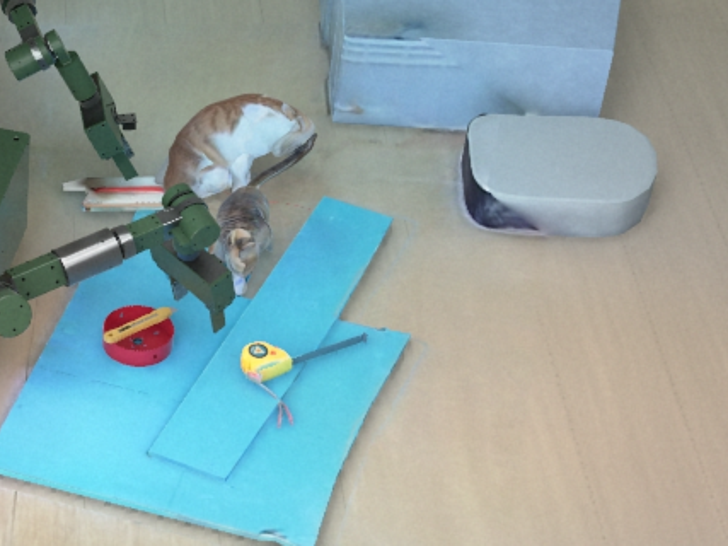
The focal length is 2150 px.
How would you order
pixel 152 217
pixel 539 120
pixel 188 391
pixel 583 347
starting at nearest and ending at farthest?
pixel 152 217 → pixel 188 391 → pixel 583 347 → pixel 539 120

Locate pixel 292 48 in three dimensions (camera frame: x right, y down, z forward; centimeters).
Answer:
(-14.4, -45.1, 433.2)

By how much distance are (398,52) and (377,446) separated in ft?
3.013

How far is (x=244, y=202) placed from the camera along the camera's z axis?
371.4 cm

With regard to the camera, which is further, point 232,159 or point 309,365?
point 232,159

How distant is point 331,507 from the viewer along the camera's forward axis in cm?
332.8

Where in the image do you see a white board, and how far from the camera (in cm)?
[109,195], 385.3 cm

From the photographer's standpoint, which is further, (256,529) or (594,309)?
(594,309)

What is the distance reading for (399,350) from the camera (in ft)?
11.843

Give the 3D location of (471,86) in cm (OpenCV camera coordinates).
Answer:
(20.5, -35.6, 411.2)

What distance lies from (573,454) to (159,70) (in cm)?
124.1

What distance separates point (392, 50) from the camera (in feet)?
13.282

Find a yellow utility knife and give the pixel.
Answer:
(113, 336)

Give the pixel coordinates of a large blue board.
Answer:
(57,422)

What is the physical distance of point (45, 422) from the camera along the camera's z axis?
3.368 metres

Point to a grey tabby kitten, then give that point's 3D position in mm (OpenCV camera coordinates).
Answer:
(241, 241), at (-206, -53, 3615)

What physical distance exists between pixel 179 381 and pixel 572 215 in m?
0.854

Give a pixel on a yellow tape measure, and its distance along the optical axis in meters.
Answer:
(258, 365), 3.470 meters

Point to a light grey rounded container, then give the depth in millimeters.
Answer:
(619,174), 3980 millimeters

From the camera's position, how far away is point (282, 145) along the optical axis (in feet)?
12.507

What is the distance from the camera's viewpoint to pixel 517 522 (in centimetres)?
335.2

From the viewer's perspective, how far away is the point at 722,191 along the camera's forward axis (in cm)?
412.6

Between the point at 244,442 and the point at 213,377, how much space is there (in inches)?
6.14
